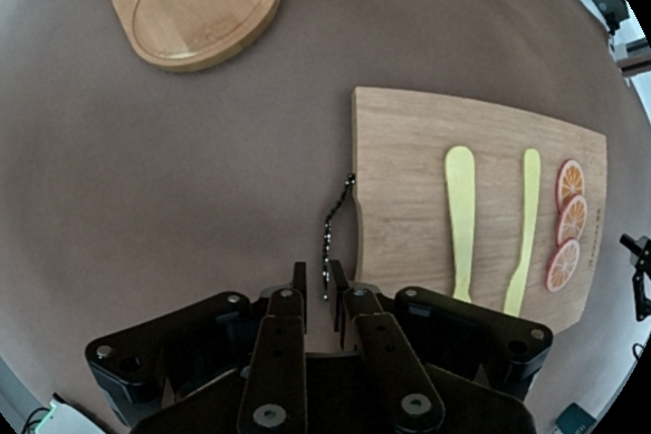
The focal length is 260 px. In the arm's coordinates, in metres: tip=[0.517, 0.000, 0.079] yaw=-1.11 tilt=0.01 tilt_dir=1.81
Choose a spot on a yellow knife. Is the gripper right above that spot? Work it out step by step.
Yellow knife: at (529, 161)
Spot straight below the gripper: (314, 253)
Error right in the picture ≈ 0.172 m
Error up in the picture ≈ 0.069 m
Picture right, in the arm's axes = (cos(yaw), sin(yaw)) = (cos(-1.11), sin(-1.11)) = (0.445, -0.896)
Picture up, in the arm's axes = (-sin(yaw), cos(yaw)) = (0.896, 0.445)
Move = error right × picture right + error up × picture up = 0.172 × (0.445, -0.896) + 0.069 × (0.896, 0.445) = (0.138, -0.123) m
Target = tip + move = (0.517, 0.000) + (0.138, -0.123) = (0.655, -0.123) m
Distance to move = √(0.138² + (-0.123)²) = 0.185 m
Lined up (within 0.02 m)? 0.185 ≥ 0.02, so no
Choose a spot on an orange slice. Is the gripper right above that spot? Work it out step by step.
Orange slice: at (565, 184)
Spot straight below the gripper: (314, 253)
Error right in the picture ≈ 0.230 m
Error up in the picture ≈ 0.052 m
Picture right, in the arm's axes = (cos(yaw), sin(yaw)) = (cos(-1.11), sin(-1.11)) = (0.445, -0.896)
Picture up, in the arm's axes = (-sin(yaw), cos(yaw)) = (0.896, 0.445)
Move = error right × picture right + error up × picture up = 0.230 × (0.445, -0.896) + 0.052 × (0.896, 0.445) = (0.149, -0.183) m
Target = tip + move = (0.517, 0.000) + (0.149, -0.183) = (0.666, -0.183) m
Distance to move = √(0.149² + (-0.183)²) = 0.236 m
Lined up (within 0.02 m)? 0.236 ≥ 0.02, so no
